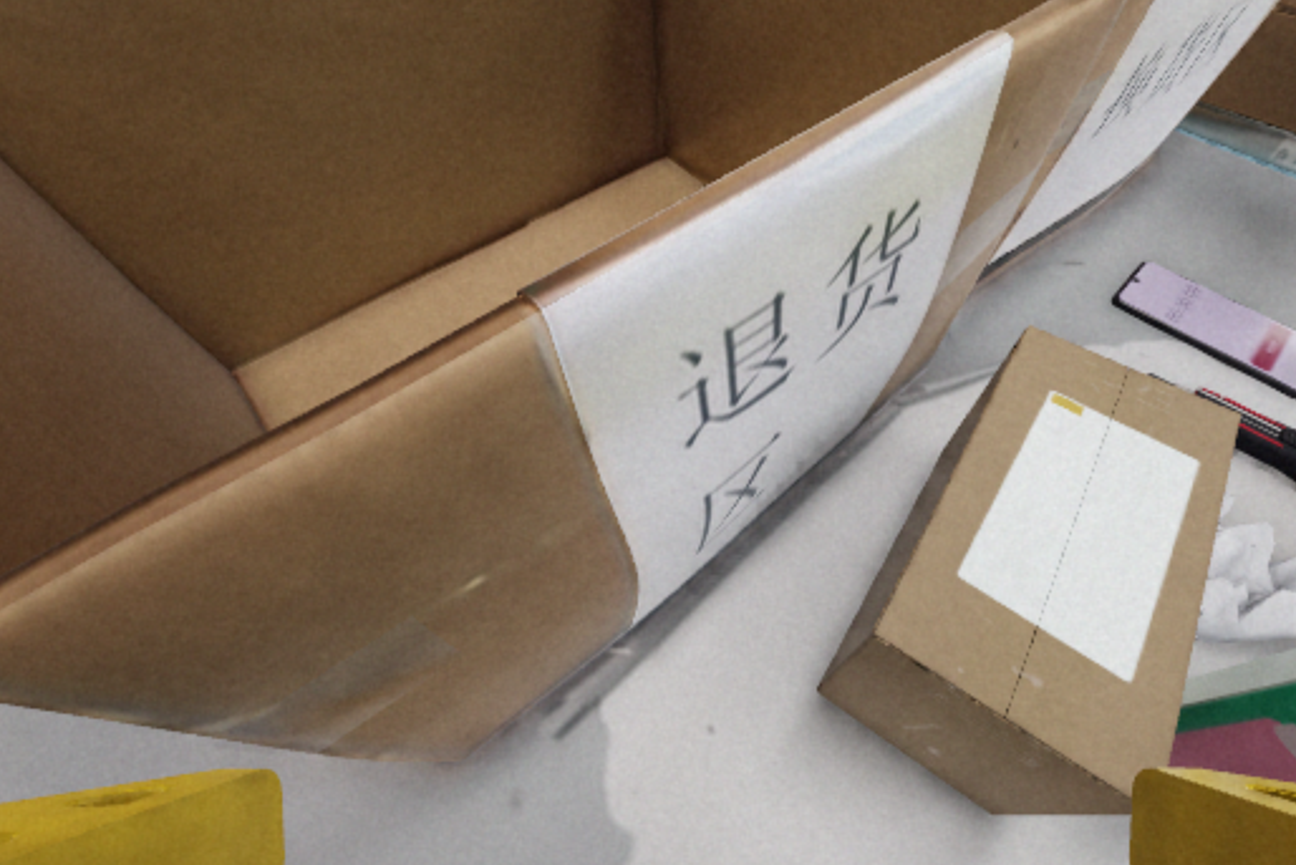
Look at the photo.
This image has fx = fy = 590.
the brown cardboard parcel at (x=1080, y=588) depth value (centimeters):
25.7
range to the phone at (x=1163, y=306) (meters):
0.535
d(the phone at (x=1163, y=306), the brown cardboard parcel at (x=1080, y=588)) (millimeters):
415
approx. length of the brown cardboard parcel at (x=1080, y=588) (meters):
0.242
